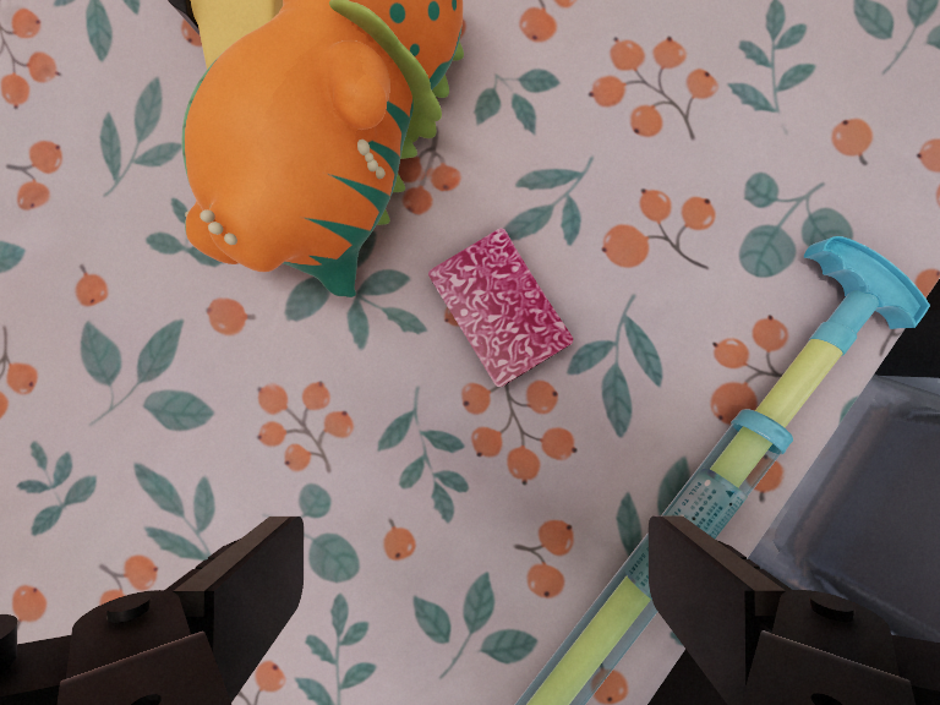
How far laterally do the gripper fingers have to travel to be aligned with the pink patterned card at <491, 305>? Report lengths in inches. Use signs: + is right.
+0.5
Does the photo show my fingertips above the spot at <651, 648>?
yes
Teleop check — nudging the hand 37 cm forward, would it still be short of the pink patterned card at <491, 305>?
no
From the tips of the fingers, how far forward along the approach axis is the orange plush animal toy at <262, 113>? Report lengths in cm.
7.0
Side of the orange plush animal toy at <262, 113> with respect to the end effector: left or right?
left
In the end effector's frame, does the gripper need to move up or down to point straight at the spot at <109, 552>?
down
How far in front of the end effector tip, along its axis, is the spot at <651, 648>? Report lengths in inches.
6.5
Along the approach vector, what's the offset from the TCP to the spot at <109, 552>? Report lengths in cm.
18.1
